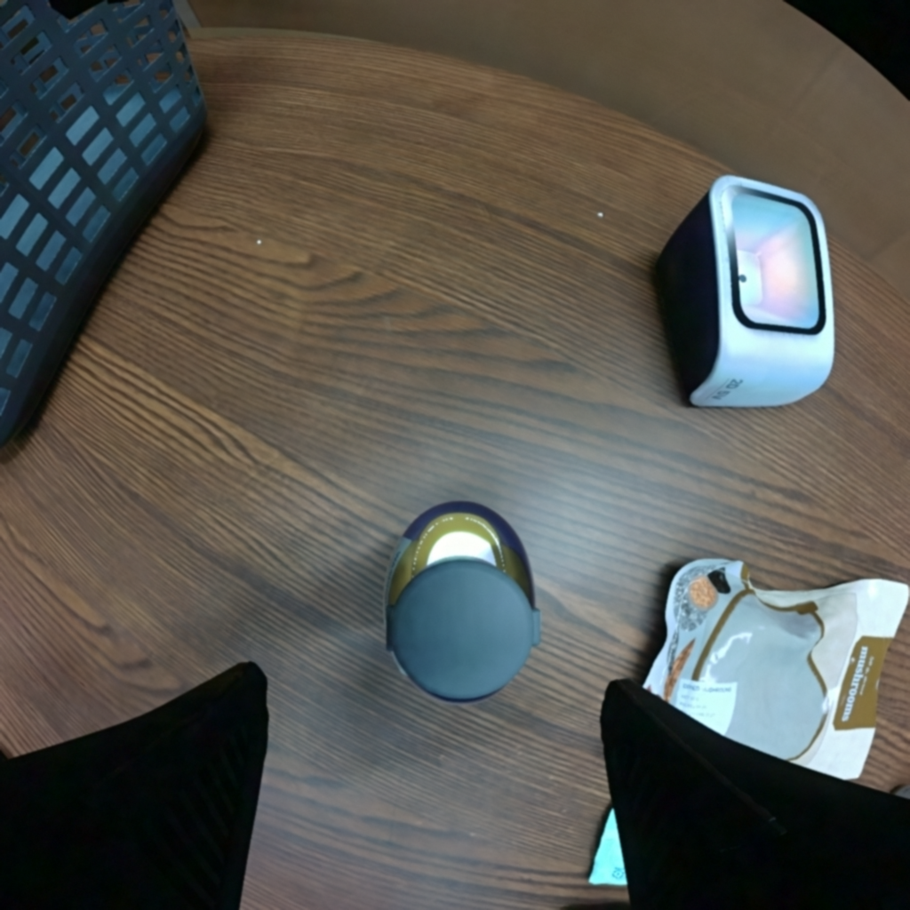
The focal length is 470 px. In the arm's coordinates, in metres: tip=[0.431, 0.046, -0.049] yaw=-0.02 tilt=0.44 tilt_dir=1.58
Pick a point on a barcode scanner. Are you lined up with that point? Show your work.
Barcode scanner: at (746, 238)
Spot straight below the gripper: (439, 676)
Error right in the picture ≈ 0.174 m
Error up in the picture ≈ 0.212 m
Picture right, in the arm's axes = (cos(yaw), sin(yaw)) = (cos(-0.02), sin(-0.02)) = (1.000, -0.020)
Picture up, in the arm's axes = (-sin(yaw), cos(yaw)) = (0.020, 1.000)
Move = error right * picture right + error up * picture up = 0.174 * (1.000, -0.020) + 0.212 * (0.020, 1.000) = (0.178, 0.209) m
New position = tip + move = (0.431, 0.046) + (0.178, 0.209) = (0.609, 0.255) m
Distance to move = sqrt(0.178^2 + 0.209^2) = 0.275 m
Lined up (within 0.02 m)? 0.275 >= 0.02, so no
